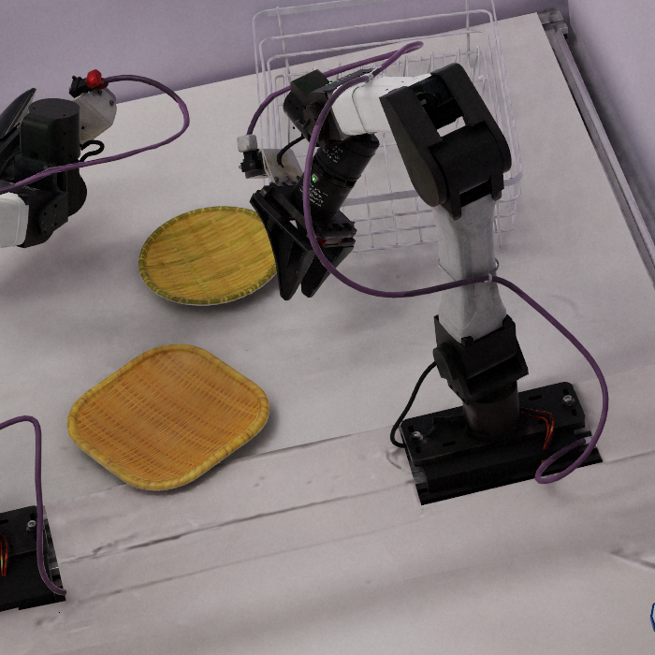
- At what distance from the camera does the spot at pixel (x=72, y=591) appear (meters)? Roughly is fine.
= 3.0
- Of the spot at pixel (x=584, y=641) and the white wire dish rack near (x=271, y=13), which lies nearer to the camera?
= spot at pixel (x=584, y=641)
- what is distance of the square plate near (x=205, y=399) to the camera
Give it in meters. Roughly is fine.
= 3.2
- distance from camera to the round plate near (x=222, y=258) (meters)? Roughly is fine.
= 3.4
